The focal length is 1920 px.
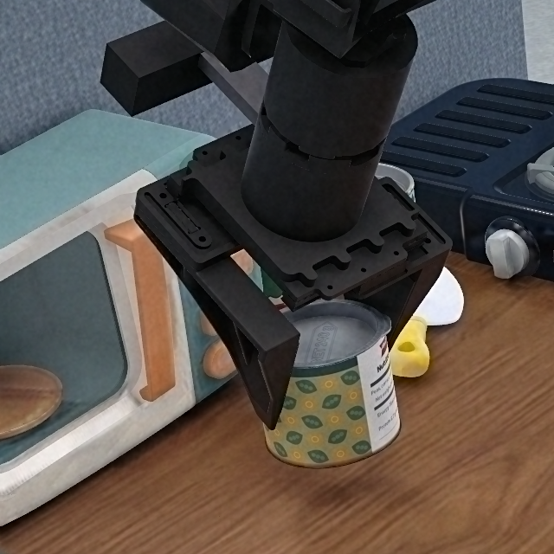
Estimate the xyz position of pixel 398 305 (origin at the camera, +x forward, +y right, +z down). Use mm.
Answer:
(914, 58, 14)

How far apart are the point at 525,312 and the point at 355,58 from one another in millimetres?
347

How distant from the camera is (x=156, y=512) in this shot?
3.161 feet

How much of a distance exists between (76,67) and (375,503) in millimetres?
303

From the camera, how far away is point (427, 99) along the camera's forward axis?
1.30 meters

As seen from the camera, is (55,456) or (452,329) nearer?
(55,456)

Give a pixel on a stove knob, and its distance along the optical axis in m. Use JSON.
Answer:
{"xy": [512, 247], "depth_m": 1.117}

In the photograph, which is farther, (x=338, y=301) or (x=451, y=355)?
(x=451, y=355)

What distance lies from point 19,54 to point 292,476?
0.27 m

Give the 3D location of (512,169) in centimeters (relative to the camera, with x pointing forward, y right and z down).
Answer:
(116.7, 14.3, -6.5)

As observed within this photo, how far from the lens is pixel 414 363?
1035 millimetres

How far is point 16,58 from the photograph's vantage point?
1034 millimetres

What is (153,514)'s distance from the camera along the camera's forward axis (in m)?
0.96

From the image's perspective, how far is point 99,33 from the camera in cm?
107.3

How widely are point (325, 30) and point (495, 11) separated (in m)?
0.59

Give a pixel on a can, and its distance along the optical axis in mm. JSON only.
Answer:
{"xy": [351, 425], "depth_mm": 902}

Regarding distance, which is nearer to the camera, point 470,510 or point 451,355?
point 470,510

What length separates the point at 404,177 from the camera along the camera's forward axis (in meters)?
1.16

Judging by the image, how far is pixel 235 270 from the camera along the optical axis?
871mm
